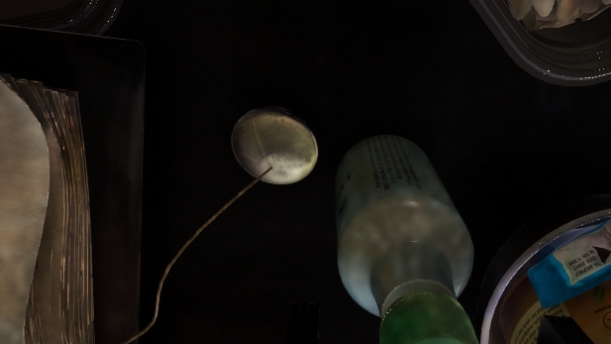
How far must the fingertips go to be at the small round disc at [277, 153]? Approx. 5.3 in.
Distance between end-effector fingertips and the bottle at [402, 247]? Approx. 1.4 in.
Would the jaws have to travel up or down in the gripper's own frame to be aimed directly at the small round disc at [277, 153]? Up.
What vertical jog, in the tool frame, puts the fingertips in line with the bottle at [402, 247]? 0.5 in up.
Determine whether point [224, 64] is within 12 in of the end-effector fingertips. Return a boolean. True
